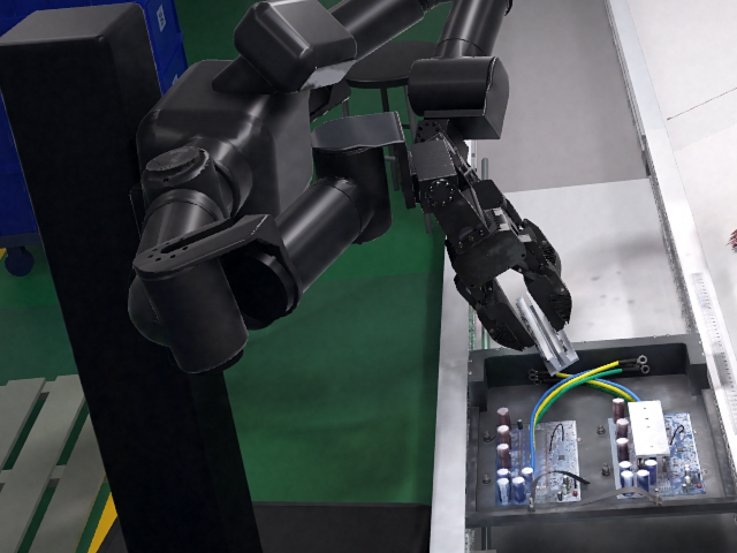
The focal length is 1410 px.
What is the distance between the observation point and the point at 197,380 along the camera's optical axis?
6.614ft

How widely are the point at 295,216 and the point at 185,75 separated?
50.6 cm

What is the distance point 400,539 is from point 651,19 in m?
1.397

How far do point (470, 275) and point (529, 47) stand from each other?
1.834m

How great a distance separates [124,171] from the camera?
6.000 ft

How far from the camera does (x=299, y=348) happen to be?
11.500 ft

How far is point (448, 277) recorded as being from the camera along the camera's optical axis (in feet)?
6.878

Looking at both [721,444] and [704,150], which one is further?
[704,150]

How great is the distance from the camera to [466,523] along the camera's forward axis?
5.139 feet

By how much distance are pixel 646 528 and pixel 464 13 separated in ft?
2.352

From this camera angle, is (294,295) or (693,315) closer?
(294,295)

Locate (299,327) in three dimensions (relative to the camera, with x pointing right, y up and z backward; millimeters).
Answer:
(-174, -130, -3601)

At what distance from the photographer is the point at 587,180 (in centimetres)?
260.8

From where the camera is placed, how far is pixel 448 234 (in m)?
1.530

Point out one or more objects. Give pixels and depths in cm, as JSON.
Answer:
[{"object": "heat sink", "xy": [651, 419], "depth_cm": 164.3}]

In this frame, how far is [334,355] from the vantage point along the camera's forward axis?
3450 millimetres

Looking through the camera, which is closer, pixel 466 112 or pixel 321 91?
pixel 466 112

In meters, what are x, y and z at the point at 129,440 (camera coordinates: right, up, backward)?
(-0.345, -0.237, -2.041)
